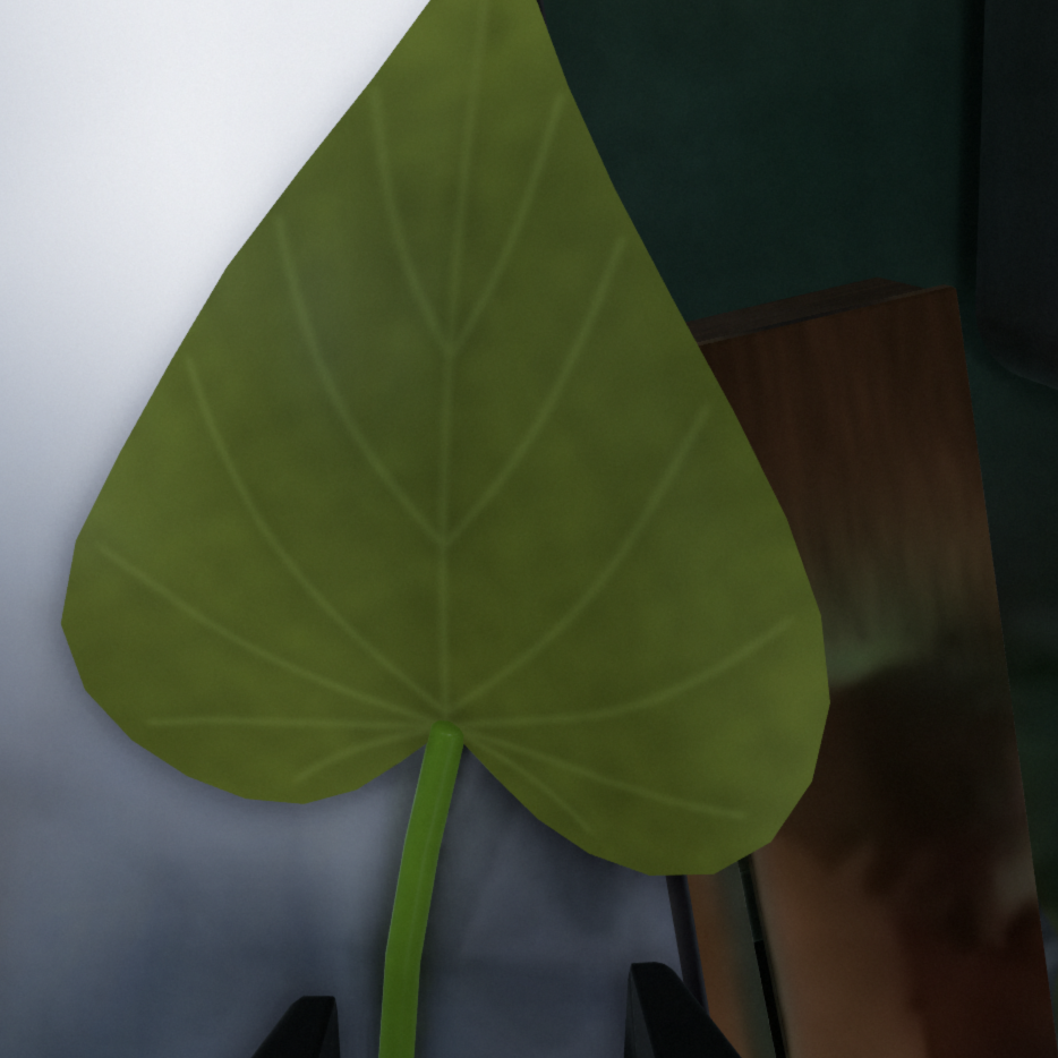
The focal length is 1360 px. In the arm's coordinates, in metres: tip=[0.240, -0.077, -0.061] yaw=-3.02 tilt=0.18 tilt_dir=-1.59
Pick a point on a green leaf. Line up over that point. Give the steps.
Green leaf: at (495, 383)
Going straight down, the gripper lands at: (480, 974)
Gap right in the picture ≈ 0.001 m
Gap up in the picture ≈ 0.053 m
Picture right, in the arm's axes = (cos(yaw), sin(yaw)) = (cos(-3.02), sin(-3.02)) = (-0.993, -0.121)
Picture up, in the arm's axes = (-sin(yaw), cos(yaw)) = (0.121, -0.993)
Move = gap right · picture right + gap up · picture up = 0.001 · (-0.993, -0.121) + 0.053 · (0.121, -0.993) = (0.005, -0.053) m
Goal = tip + move = (0.240, -0.077) + (0.005, -0.053) = (0.245, -0.130) m
Distance to move = √(0.005² + (-0.053)²) = 0.053 m
Lined up already (within 0.02 m)? 0.053 ≥ 0.02, so no
